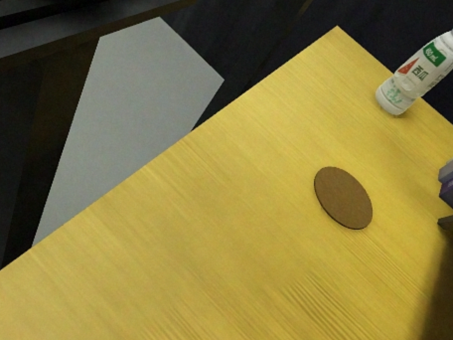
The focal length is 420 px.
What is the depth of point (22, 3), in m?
0.258
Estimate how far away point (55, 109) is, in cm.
38.1
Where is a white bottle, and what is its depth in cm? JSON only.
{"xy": [416, 78], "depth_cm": 73.8}
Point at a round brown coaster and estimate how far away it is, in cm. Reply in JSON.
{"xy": [358, 215], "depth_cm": 58.2}
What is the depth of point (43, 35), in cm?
26.4
